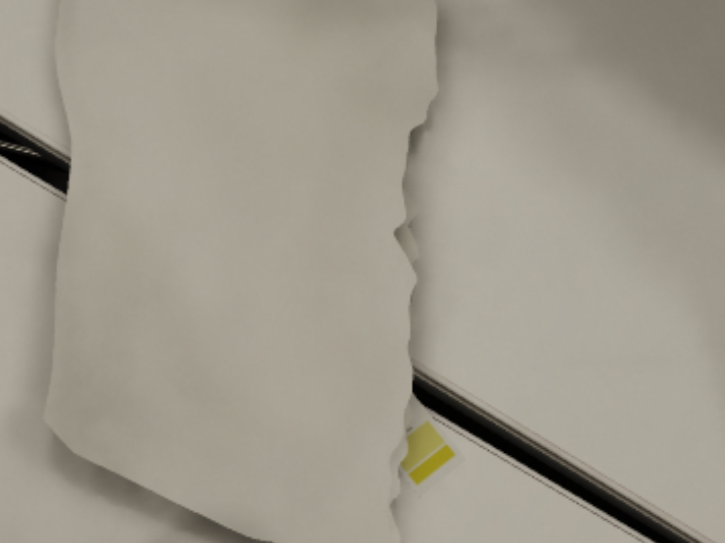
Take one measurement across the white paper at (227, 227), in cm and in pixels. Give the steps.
True size ≈ 12.6 cm
Opposite edges: (65, 215), (416, 243)
Apparent size = √((416 - 65)² + (243 - 215)²) = 352 px
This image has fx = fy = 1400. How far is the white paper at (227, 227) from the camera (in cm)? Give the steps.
Depth = focal length × true size / apparent size = 1400 × 12.6 / 352 = 50.1 cm
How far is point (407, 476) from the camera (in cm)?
49.4
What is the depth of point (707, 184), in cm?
52.7
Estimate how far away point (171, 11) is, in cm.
52.6
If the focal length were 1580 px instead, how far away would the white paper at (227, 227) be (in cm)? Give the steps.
Depth = focal length × true size / apparent size = 1580 × 12.6 / 352 = 56.6 cm
